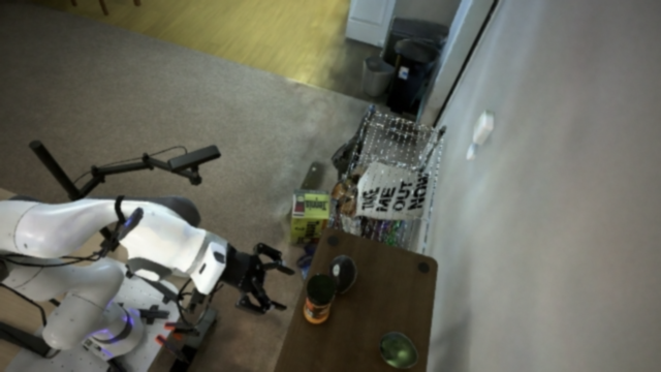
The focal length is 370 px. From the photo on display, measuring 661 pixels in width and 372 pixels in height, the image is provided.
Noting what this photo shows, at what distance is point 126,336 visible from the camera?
1.25 metres

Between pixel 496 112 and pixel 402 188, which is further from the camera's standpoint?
pixel 402 188

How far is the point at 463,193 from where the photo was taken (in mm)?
1288

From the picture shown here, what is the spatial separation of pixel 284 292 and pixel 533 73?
1780 millimetres

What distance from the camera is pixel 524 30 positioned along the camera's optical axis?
117.3 cm

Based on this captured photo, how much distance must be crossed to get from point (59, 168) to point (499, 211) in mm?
1332

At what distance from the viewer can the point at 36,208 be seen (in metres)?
0.74

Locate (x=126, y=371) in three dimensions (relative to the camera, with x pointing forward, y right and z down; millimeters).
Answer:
(1279, -711, 646)

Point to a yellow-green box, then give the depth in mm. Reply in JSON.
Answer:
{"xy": [303, 212], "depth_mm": 2241}

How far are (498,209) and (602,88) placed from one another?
37.5cm

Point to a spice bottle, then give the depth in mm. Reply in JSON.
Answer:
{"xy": [315, 313], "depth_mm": 738}

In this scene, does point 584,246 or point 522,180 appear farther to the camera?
point 522,180

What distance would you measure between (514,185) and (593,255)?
1.200 feet

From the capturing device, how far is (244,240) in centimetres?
240.6

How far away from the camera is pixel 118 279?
1110 millimetres

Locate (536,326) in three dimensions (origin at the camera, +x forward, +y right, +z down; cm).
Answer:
(62.6, 35.1, 23.9)

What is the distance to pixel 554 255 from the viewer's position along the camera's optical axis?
0.64 m

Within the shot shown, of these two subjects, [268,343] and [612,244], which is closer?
[612,244]

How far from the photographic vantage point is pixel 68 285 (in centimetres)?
98.2
